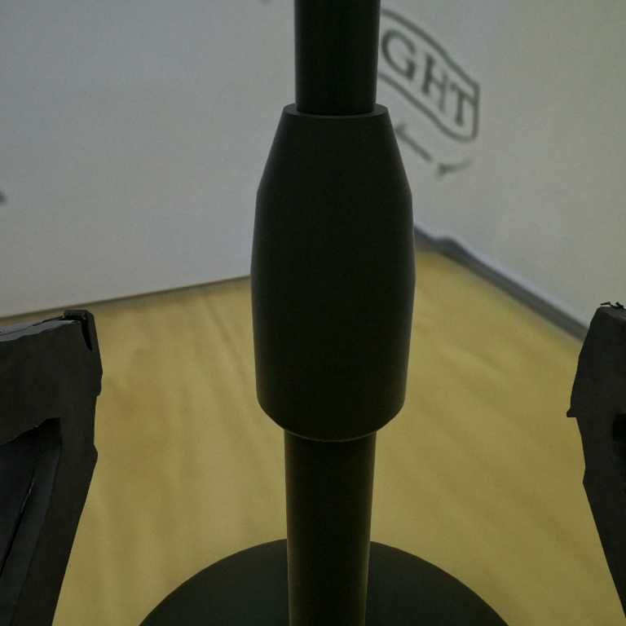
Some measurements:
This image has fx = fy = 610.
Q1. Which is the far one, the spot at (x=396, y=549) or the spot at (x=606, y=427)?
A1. the spot at (x=396, y=549)

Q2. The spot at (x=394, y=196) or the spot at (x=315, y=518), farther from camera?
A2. the spot at (x=315, y=518)

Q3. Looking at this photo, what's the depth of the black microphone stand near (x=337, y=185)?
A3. 2.9 inches

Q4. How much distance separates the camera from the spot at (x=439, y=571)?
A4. 7.2 inches

